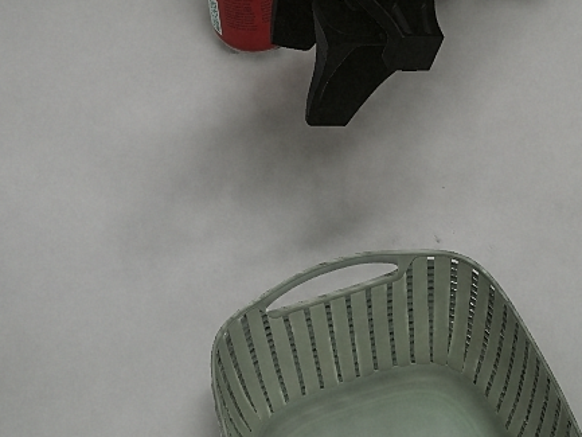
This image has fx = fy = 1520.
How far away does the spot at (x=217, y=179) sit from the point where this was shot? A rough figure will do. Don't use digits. ninety-one centimetres
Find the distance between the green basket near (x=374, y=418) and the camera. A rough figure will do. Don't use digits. eighty centimetres
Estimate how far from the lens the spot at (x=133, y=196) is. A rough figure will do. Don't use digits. ninety centimetres
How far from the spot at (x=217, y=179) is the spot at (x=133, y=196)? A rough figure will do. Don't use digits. five centimetres
